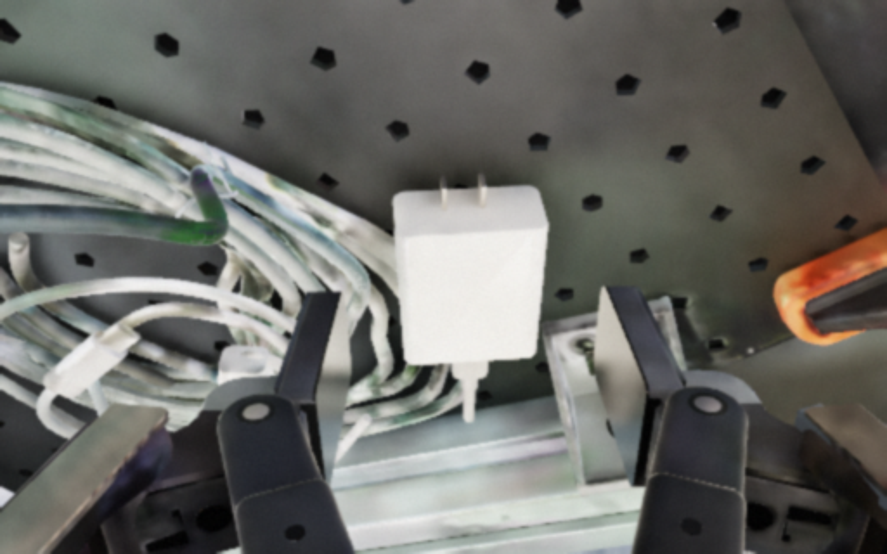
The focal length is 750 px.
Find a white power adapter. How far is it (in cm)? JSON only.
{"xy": [499, 236], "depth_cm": 18.3}
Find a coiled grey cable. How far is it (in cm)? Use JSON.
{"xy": [84, 158], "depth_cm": 16.8}
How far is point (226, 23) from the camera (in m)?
0.17
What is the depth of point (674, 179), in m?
0.20
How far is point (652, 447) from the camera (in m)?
0.12
